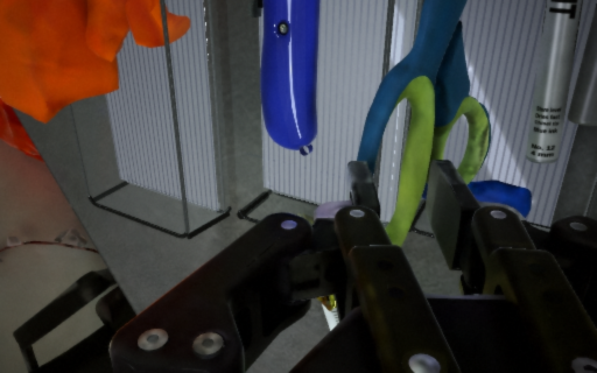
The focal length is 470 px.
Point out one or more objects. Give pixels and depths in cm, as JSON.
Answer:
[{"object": "silver marker", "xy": [555, 83], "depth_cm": 18.9}]

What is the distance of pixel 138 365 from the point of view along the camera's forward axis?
3.17 inches

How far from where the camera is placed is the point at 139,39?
0.20m

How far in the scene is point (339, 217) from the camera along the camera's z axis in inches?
4.93

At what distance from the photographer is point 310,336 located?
35.3cm

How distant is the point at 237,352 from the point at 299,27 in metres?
0.15

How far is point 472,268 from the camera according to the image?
13.0 cm

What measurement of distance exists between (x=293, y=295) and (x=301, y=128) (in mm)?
110

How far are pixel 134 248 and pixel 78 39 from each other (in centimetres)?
26.2

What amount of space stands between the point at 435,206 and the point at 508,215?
0.04m

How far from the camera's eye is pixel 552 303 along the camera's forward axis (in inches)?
3.41

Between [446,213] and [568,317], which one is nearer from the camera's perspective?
[568,317]

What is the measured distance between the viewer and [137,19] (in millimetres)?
193

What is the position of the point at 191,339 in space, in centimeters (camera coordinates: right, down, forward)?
(-1.9, 2.8, 8.5)

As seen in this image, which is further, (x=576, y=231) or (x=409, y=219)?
(x=409, y=219)

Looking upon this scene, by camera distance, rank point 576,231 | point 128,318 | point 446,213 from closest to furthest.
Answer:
point 576,231
point 446,213
point 128,318

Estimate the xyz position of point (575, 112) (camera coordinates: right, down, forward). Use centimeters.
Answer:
(11.1, -3.0, 19.0)

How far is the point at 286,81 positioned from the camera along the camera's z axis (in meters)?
0.21
